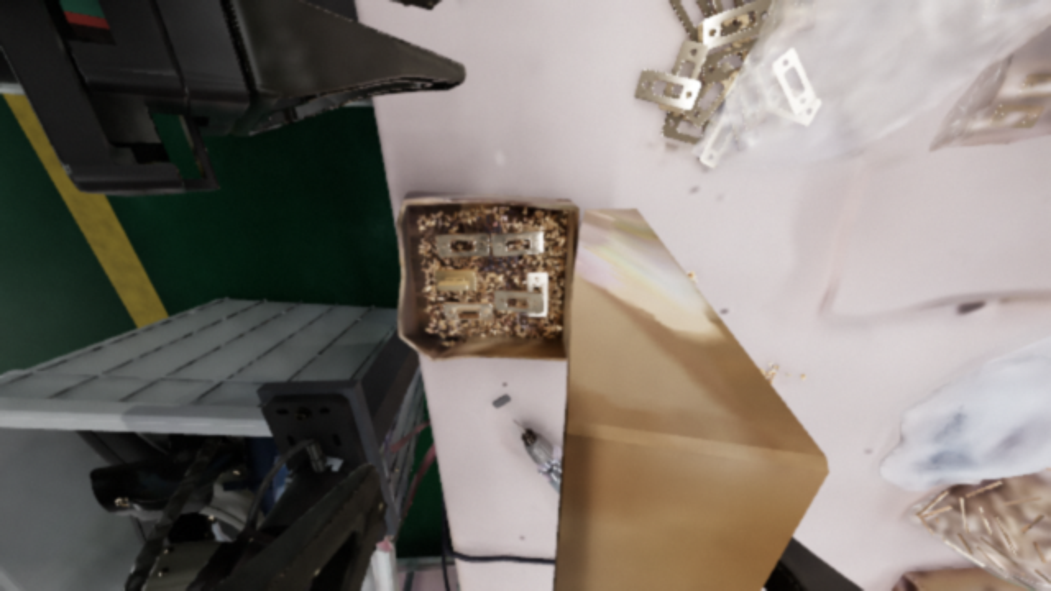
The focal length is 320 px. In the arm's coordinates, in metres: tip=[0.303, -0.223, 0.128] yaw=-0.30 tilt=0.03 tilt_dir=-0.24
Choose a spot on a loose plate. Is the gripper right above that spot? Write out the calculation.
Loose plate: at (480, 248)
Going straight down, the gripper lands at: (521, 269)
Gap right in the image ≈ -0.030 m
Gap up in the image ≈ 0.021 m
Image right, in the arm's axes = (cos(yaw), sin(yaw)) = (cos(-0.30), sin(-0.30)) = (0.955, -0.296)
Image up, in the arm's axes = (-sin(yaw), cos(yaw)) = (0.296, 0.955)
Move = gap right × image right + gap up × image up = -0.030 × (0.955, -0.296) + 0.021 × (0.296, 0.955) = (-0.022, 0.029) m
Goal = tip + move = (0.303, -0.223) + (-0.022, 0.029) = (0.281, -0.194) m
Distance to move = √((-0.022)² + 0.029²) = 0.036 m
Lined up (within 0.02 m)? 0.036 ≥ 0.02, so no
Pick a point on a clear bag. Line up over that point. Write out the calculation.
Clear bag: at (1012, 100)
Going straight down, the gripper lands at: (521, 269)
Gap right in the image ≈ 0.318 m
Gap up in the image ≈ 0.105 m
Image right, in the arm's axes = (cos(yaw), sin(yaw)) = (cos(-0.30), sin(-0.30)) = (0.955, -0.296)
Image up, in the arm's axes = (-sin(yaw), cos(yaw)) = (0.296, 0.955)
Move = gap right × image right + gap up × image up = 0.318 × (0.955, -0.296) + 0.105 × (0.296, 0.955) = (0.335, 0.006) m
Goal = tip + move = (0.303, -0.223) + (0.335, 0.006) = (0.638, -0.217) m
Distance to move = √(0.335² + 0.006²) = 0.335 m
Already lined up (within 0.02 m)? 0.335 ≥ 0.02, so no
